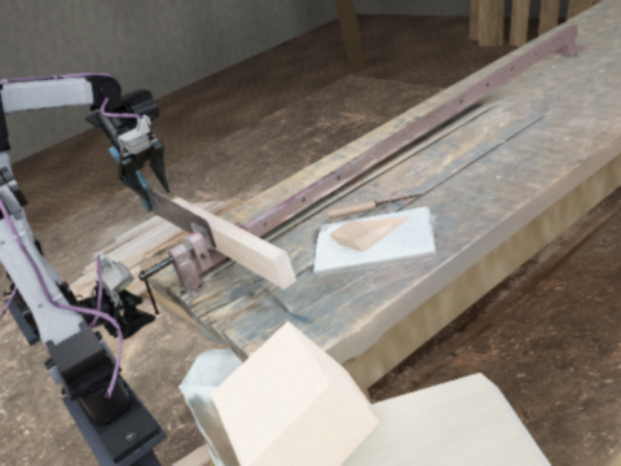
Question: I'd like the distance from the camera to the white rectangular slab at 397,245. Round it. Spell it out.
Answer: One hundred twenty centimetres.

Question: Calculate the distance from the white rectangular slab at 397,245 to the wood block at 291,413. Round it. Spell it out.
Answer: Eighty centimetres.

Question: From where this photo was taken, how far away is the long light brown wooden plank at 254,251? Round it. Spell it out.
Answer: One hundred nine centimetres.

